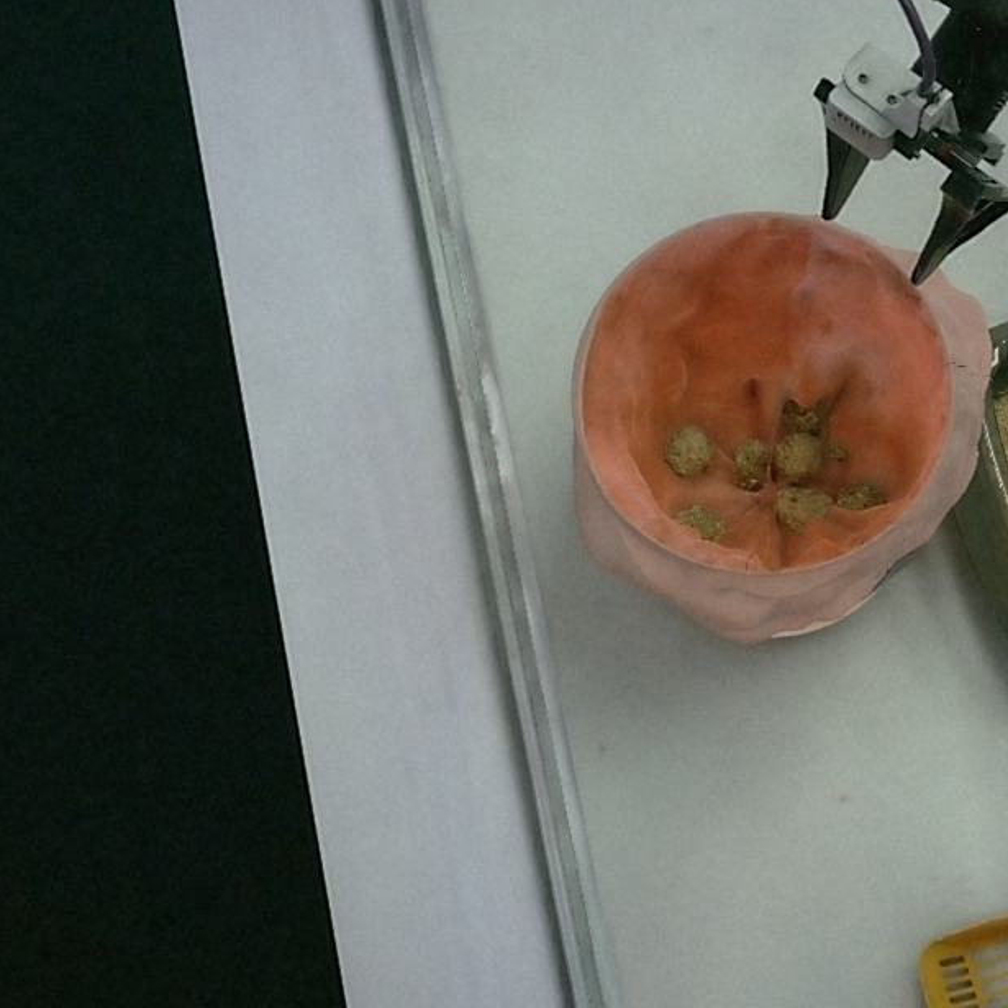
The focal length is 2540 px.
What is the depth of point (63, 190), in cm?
269.2
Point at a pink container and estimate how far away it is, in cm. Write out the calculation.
Position in the image: (930, 328)
Edges: (665, 601), (871, 236)
Size in the image = sqrt((871 - 665)^2 + (601 - 236)^2) = 419 px
Actual size: about 26.5 cm
Depth = focal length * actual size / size in the image = 2540 * 26.5 / 419 = 160.6 cm
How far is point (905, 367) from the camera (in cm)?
168.0
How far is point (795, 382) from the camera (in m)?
1.762
